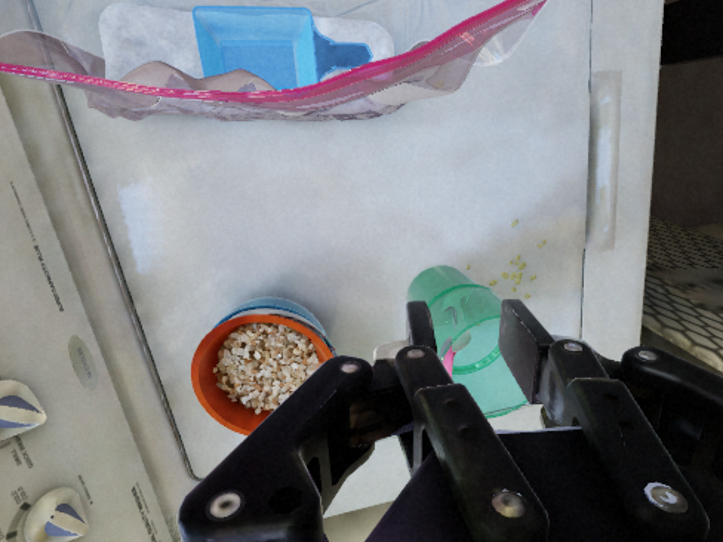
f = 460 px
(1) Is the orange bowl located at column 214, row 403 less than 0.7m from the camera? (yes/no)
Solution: yes
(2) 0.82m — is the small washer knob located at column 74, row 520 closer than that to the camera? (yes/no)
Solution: yes
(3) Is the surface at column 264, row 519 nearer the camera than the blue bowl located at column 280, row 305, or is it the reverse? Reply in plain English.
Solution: Of the surface at column 264, row 519 and the blue bowl located at column 280, row 305, the shallower in depth is the surface at column 264, row 519.
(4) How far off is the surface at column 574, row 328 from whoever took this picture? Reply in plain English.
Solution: The surface at column 574, row 328 is at a depth of 0.49m.
